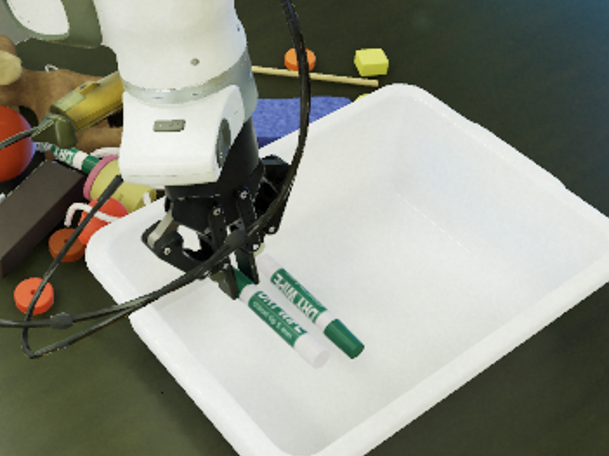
camera to the point at (389, 129) distance pls
Reply in plain English.
Answer: The point at (389, 129) is at a depth of 926 mm.
How far off is the point at (448, 307) from the dark block at (35, 217)? Reply in plain English.
Answer: The dark block at (35, 217) and the point at (448, 307) are 377 mm apart.
What's the camera depth reading for the point at (530, 188)? Reply in plain English.
Answer: The point at (530, 188) appears at a camera distance of 847 mm.
